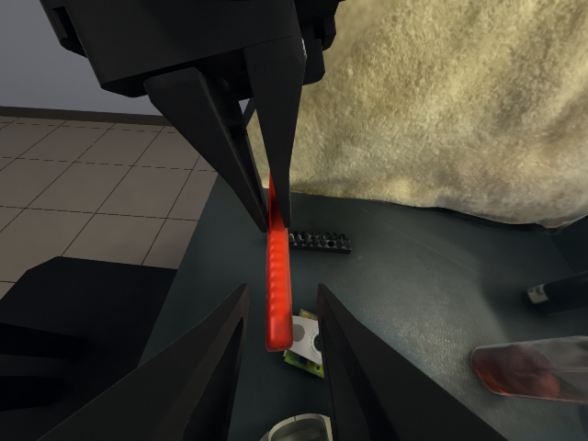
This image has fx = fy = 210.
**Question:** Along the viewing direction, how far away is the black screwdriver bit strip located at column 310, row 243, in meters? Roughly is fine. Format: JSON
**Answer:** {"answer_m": 0.22}

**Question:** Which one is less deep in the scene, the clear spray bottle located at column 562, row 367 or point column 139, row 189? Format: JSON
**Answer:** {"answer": "clear spray bottle located at column 562, row 367"}

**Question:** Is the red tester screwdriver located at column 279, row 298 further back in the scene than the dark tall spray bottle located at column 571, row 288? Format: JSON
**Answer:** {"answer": false}

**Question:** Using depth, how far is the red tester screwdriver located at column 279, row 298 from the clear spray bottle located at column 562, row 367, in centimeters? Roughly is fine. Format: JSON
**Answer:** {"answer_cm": 16}

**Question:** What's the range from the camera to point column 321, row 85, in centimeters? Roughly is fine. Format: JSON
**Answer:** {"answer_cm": 20}

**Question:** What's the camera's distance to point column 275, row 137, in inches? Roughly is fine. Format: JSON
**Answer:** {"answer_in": 3}

